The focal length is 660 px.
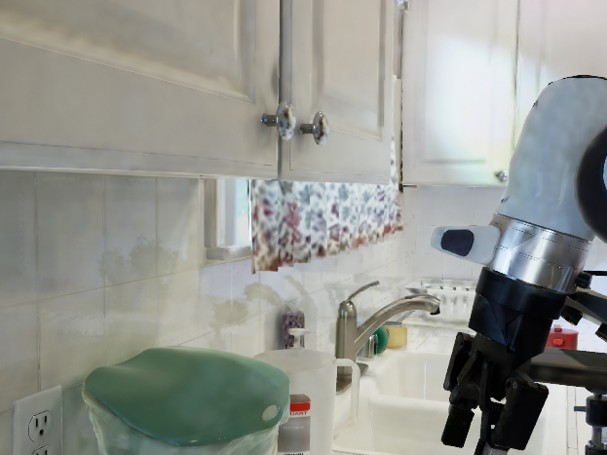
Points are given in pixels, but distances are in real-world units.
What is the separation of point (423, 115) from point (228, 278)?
49.76 inches

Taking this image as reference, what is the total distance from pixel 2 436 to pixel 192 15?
19.93 inches

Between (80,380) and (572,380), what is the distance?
579 millimetres

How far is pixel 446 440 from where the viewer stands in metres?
0.616

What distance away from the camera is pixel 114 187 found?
2.828 feet

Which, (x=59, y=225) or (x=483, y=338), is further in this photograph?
(x=59, y=225)

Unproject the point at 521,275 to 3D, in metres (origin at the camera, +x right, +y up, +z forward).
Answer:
(0.179, -0.039, 0.529)

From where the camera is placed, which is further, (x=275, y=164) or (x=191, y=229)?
(x=191, y=229)

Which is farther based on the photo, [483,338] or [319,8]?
[319,8]

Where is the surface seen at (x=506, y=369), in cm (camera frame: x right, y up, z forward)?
(17.0, -12.0, 54.1)

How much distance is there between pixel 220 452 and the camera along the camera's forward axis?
0.723 metres

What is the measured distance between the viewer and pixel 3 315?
0.705 metres

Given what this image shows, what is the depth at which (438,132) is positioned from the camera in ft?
7.154

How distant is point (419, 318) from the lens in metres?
2.305

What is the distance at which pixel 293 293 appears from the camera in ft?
4.661

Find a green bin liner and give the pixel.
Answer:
(153, 452)

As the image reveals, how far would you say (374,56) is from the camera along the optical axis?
32.51 inches

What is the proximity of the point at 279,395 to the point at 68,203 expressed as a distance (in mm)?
350
